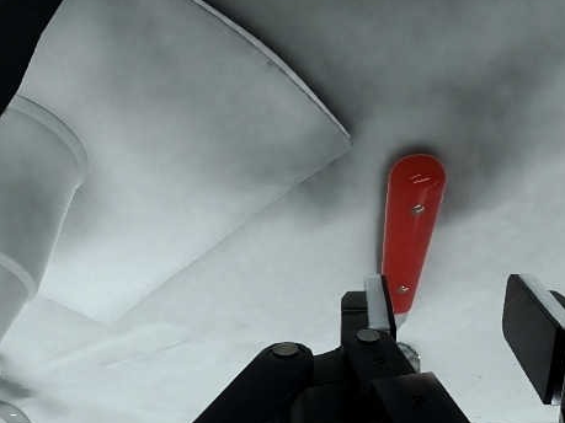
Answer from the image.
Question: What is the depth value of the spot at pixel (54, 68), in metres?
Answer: 0.139 metres

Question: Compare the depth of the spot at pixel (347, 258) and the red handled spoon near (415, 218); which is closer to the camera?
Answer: The red handled spoon near (415, 218)

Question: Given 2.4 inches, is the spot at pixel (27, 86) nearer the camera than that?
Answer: No

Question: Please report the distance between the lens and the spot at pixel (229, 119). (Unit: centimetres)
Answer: 14.7 centimetres

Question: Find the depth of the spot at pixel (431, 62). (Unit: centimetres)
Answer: 13.9 centimetres

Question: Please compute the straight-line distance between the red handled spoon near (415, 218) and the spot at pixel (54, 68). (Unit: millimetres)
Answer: 108 millimetres

